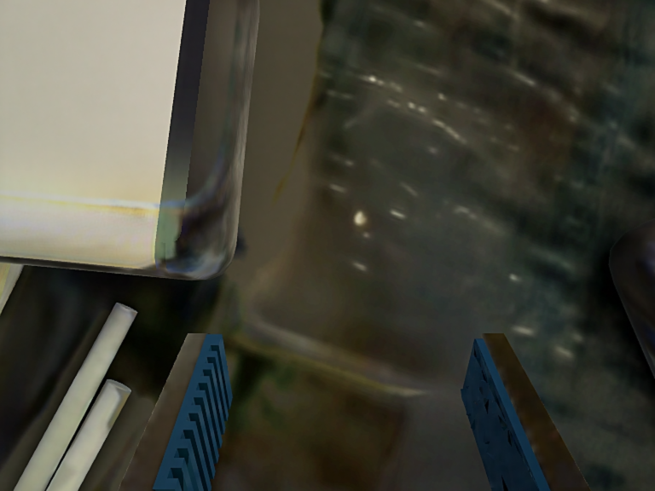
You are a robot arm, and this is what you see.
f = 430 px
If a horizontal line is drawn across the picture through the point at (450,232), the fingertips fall below it.
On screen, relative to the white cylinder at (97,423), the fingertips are higher.
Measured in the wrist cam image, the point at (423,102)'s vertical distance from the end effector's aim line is 0.020 m up.
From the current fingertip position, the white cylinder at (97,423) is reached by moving 0.143 m left, 0.137 m down and 0.085 m forward.
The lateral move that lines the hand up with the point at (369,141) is 0.024 m right.
